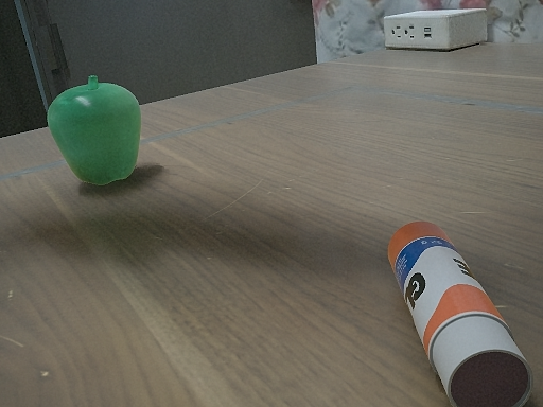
- Which of the surface at <353, 374> and the glue stick near <471, 364> is at the greater distance from the camera?
= surface at <353, 374>
- distance camera the surface at <472, 294>
(in m) Number only.
= 0.207
- Depth to the white power socket box near <471, 31>, please. (in m) Number only.
= 0.856
- The surface at <152, 224> is how far from the camera in m? Number only.
= 0.394
- Can you tell how far the surface at <338, 346> is from the camera in m? Number only.
= 0.237
- Which is at less depth: the surface at <326, 307> or the surface at <12, 1>?
= surface at <326, 307>
